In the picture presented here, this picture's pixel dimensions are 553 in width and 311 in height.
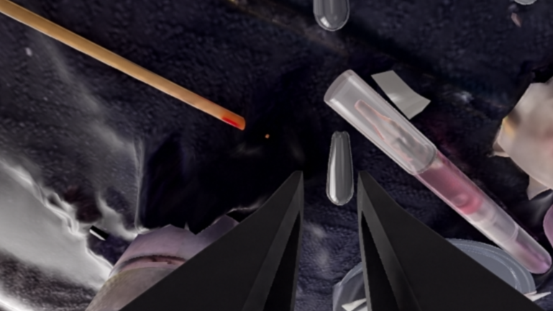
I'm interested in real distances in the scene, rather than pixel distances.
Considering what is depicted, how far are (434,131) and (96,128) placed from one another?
0.12m

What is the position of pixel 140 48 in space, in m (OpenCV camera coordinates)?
(-0.042, -0.035, 0.104)

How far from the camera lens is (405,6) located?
0.07 metres

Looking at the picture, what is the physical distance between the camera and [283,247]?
7.9cm

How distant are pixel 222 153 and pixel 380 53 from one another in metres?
0.07

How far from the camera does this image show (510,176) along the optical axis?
0.10 meters

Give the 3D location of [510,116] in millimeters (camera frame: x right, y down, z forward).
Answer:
(75, -12, 83)

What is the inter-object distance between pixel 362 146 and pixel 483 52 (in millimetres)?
51

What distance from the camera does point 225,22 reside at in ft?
0.31

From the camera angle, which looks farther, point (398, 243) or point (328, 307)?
point (328, 307)

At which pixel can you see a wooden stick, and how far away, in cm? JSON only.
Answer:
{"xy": [240, 122], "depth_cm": 10.7}

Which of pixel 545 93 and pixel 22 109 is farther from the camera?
pixel 22 109

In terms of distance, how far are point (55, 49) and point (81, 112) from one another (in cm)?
2.4

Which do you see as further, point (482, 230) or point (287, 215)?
point (482, 230)

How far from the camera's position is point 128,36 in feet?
0.34

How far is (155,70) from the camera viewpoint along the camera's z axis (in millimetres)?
108

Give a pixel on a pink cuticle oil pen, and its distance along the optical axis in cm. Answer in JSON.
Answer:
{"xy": [449, 189], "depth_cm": 9.6}

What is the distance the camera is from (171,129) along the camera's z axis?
0.12 m

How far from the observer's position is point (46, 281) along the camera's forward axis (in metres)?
0.19
